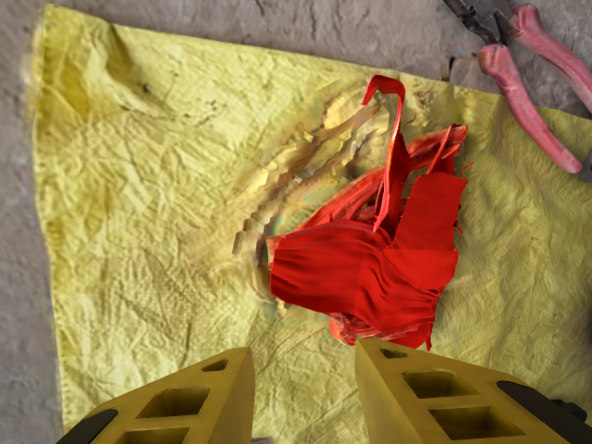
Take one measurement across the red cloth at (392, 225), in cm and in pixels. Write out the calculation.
True size: about 14.9 cm
Endpoints: (330, 320), (460, 124)
Apparent size = sqrt((460 - 330)^2 + (320 - 124)^2) = 235 px
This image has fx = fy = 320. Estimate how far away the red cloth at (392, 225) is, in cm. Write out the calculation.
Depth = focal length * true size / apparent size = 320 * 14.9 / 235 = 20.3 cm
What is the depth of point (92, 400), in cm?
19.2
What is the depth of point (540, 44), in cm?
22.4
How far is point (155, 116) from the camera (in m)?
0.164
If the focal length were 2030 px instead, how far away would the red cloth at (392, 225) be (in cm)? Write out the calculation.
Depth = focal length * true size / apparent size = 2030 * 14.9 / 235 = 128.7 cm
